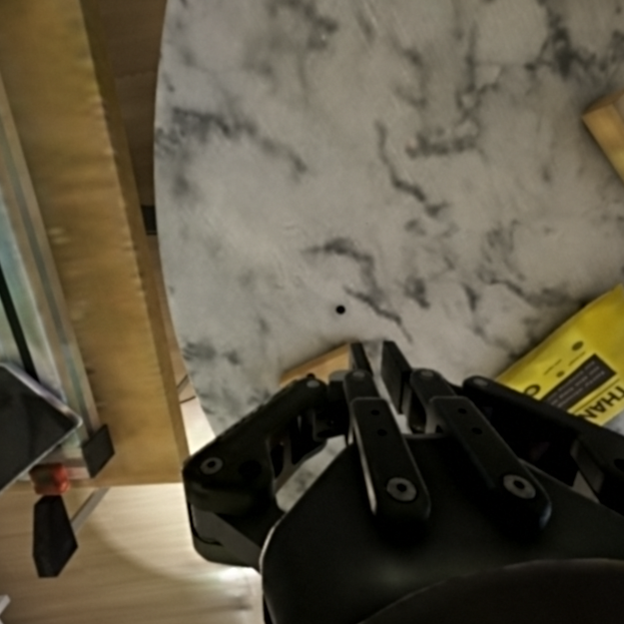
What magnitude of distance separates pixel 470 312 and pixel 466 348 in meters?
0.033

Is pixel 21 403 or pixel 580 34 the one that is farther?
pixel 21 403

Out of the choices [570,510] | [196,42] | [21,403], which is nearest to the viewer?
[570,510]

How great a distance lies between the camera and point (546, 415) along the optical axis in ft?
0.315

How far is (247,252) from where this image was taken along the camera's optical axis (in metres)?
0.240

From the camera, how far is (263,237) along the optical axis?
23.7 centimetres

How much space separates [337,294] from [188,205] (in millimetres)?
132

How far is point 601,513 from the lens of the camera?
0.067 metres

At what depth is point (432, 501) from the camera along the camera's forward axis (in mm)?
70

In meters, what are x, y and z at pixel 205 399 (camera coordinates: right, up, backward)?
(-0.096, -0.079, -0.276)

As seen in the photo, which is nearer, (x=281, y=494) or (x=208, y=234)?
(x=208, y=234)

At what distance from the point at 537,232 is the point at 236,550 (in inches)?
11.08

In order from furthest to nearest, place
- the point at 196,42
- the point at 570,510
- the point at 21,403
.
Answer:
1. the point at 21,403
2. the point at 196,42
3. the point at 570,510

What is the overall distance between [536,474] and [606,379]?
25.8cm

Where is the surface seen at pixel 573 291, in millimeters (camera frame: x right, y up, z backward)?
(216, 16, -252)

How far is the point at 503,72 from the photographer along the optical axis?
0.209 metres

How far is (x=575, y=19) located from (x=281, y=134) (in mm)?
205

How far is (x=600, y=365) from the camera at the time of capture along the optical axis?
25.0cm

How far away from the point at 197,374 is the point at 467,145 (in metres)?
0.279

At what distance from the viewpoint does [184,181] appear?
22.5 cm

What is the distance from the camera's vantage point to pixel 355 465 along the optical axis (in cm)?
8.0

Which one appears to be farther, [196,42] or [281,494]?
[281,494]

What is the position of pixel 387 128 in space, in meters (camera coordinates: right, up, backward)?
(0.053, 0.130, -0.217)
